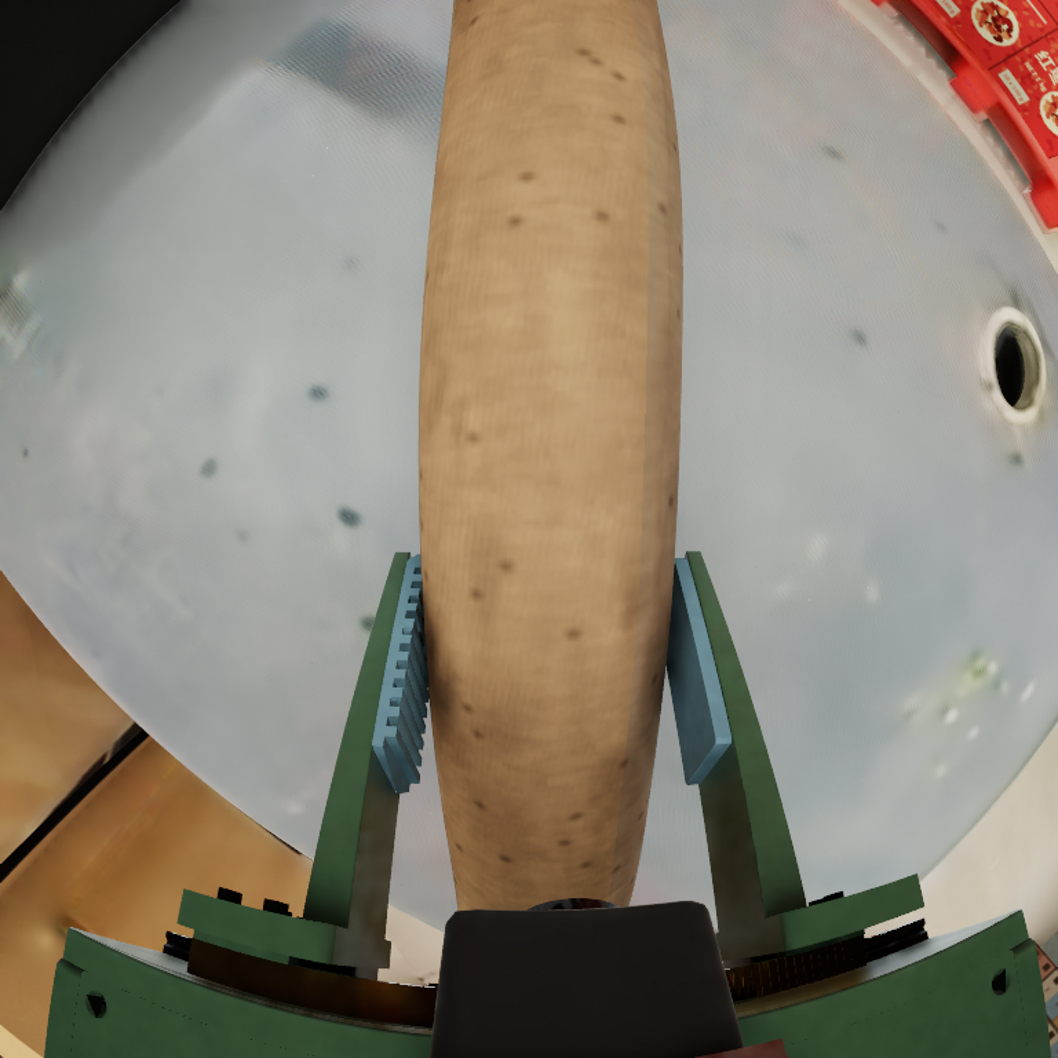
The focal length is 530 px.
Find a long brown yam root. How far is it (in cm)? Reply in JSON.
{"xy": [576, 124], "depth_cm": 7.7}
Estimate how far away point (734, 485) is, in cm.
22.2
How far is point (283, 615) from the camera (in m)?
0.227
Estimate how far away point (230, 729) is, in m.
0.239
